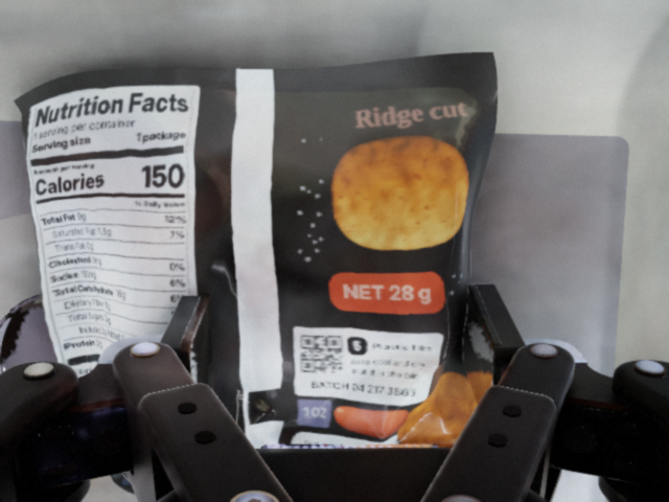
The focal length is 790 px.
**Question:** Depth to the spot at pixel (211, 408), please. In millimetres, please. Return JSON.
**Answer:** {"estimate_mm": 124}

**Question:** Report the depth value at the spot at pixel (105, 28). In millimetres, please. Return JSON.
**Answer:** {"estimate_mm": 204}

**Question:** What's the range from the camera to the spot at pixel (192, 0), in millimetres? Return JSON.
**Answer:** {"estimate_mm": 197}

**Question:** Say whether the spot at pixel (299, 174) is located less than 76 mm from the camera that shot this. Return JSON.
**Answer:** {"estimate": false}

